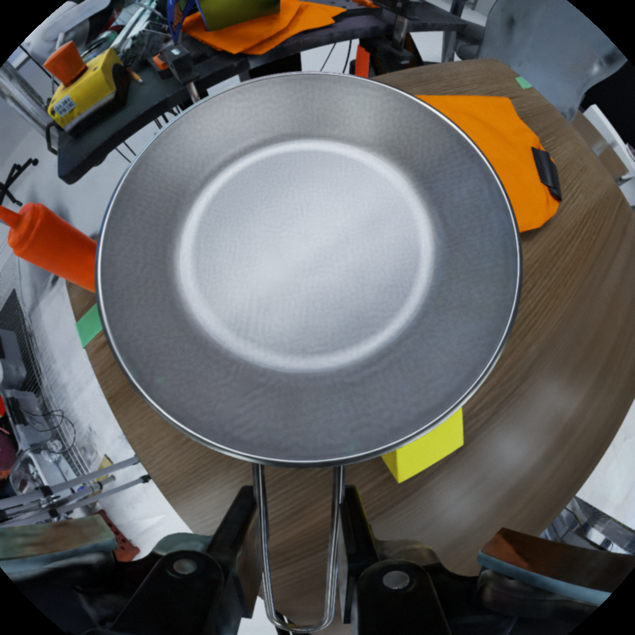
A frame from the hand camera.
<question>Please estimate how far the silver pan at 394,239 lies from the orange squeeze bottle at 41,237. Answer in centimeters.</question>
<answer>18.2</answer>
<question>How far into the scene is the yellow emergency stop box at 102,95, counting from the camera in centimeters?</question>
<answer>14.9</answer>
<question>How far away from the viewer does the silver pan at 394,239 sit in centimeters?</question>
<answer>9.2</answer>
<question>For this image, determine the depth of the black clamp at 169,56. Answer in centimeters.</question>
<answer>13.0</answer>
<question>What is the depth value of the orange squeeze bottle at 41,237 in centimeters?</question>
<answer>9.6</answer>
<question>Between point 322,36 and point 224,182, which is further from where the shot was taken?</question>
<answer>point 322,36</answer>
<question>Report the depth value at point 583,395. Answer in centimeters.</question>
<answer>15.7</answer>
